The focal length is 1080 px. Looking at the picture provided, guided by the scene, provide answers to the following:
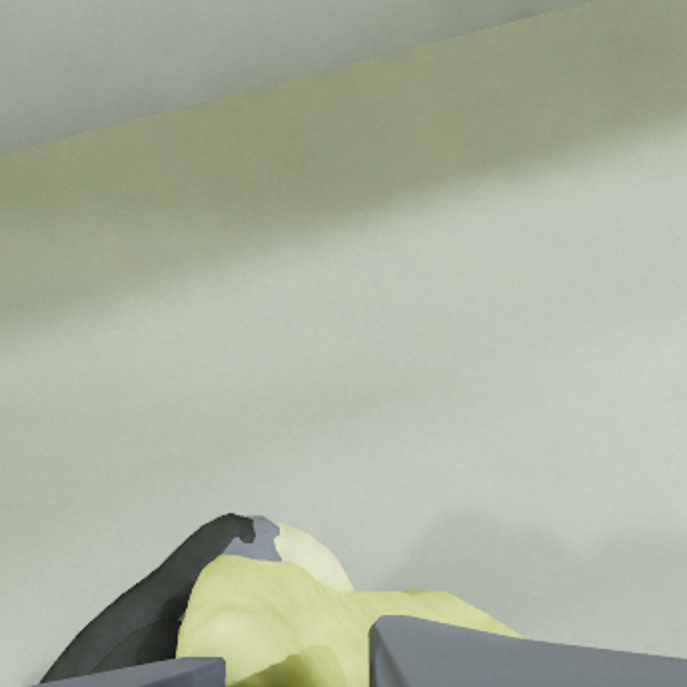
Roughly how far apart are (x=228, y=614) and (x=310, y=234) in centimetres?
16.4

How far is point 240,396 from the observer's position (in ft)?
0.656

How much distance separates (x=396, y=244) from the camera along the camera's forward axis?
230 millimetres

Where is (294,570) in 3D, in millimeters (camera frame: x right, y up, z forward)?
(-4, -20, 96)

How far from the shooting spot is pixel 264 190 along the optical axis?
0.245 meters

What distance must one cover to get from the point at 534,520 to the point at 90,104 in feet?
0.508

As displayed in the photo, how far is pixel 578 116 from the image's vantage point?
26.4 cm

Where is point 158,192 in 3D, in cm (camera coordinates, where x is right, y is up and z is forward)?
(-4.1, 3.3, 24.6)

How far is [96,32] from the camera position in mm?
256

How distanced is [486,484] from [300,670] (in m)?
0.109

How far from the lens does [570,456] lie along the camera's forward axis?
0.612ft

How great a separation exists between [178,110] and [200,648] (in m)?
0.213

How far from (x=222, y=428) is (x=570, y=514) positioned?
63 millimetres

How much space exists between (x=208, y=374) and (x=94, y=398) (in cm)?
2.1

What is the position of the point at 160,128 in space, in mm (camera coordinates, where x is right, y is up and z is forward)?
(-43, 51, 264)

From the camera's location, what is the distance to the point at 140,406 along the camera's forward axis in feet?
0.653

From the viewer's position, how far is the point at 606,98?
0.884ft

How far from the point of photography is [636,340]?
0.679ft
